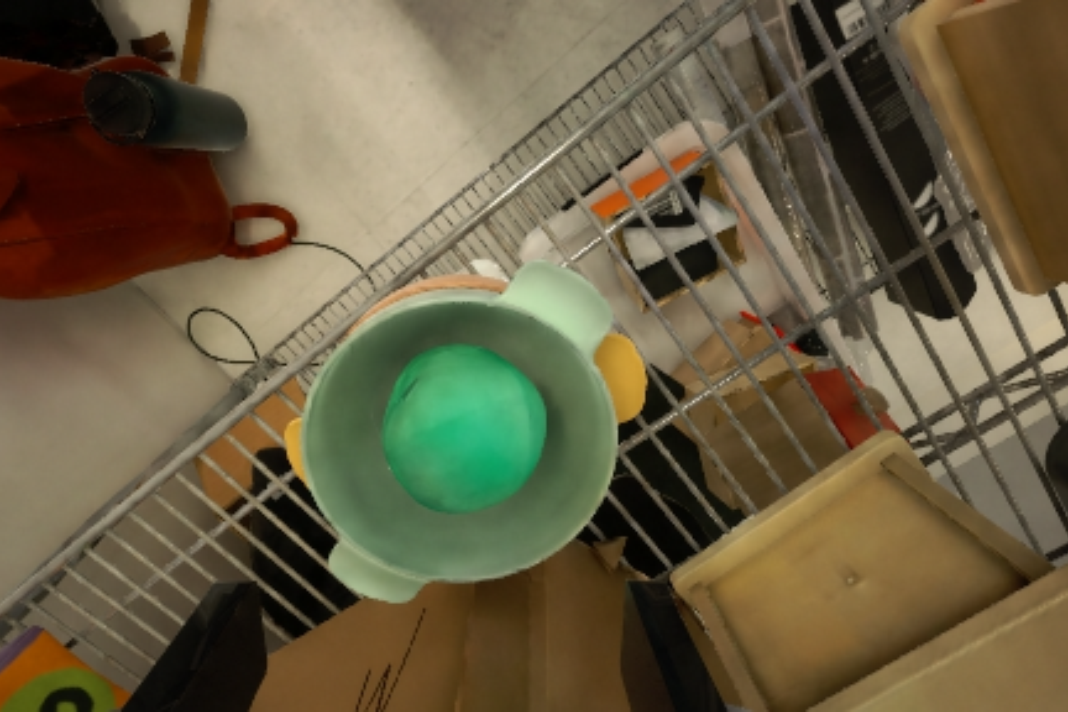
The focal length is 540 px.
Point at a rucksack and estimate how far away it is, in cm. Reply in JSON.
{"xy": [18, 216], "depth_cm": 57.4}
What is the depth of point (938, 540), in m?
0.244
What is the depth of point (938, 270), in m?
0.261
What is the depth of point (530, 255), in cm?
66.6
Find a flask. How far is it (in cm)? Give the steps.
Position in the image: (159, 112)
Endpoints: (162, 147), (166, 77)
Size in pixels = sqrt((166 - 162)^2 + (147 - 77)^2) = 70 px
Actual size ≈ 8.8 cm
Distance = focal length * actual size / size in pixels = 540 * 8.8 / 70 = 67.9 cm
